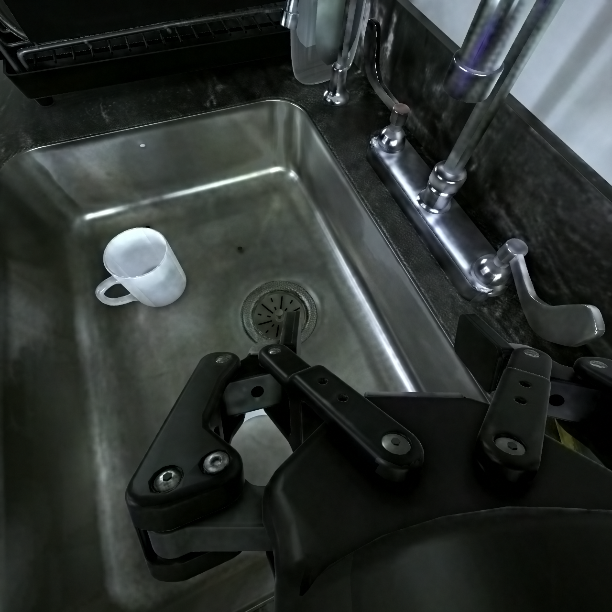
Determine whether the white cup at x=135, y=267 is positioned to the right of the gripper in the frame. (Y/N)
N
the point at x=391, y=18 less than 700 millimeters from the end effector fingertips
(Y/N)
Y
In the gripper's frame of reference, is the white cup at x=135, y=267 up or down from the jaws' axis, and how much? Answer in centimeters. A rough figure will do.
Go 5 centimeters down.
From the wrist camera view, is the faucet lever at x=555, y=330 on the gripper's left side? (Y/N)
N
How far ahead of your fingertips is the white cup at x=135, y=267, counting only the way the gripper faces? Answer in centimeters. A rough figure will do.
27 centimeters from the fingertips.
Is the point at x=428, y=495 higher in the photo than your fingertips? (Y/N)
N.
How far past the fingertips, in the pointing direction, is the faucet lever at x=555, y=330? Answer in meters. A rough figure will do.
0.05 meters.
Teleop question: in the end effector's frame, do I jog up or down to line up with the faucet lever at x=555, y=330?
You'd move down.
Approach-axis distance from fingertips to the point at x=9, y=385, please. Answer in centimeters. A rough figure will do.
Still 6 centimeters.
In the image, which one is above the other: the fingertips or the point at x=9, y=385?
The fingertips appear above the point at x=9, y=385 in the image.
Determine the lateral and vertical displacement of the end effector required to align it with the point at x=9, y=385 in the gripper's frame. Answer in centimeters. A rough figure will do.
It's 30 centimeters left and 10 centimeters down.
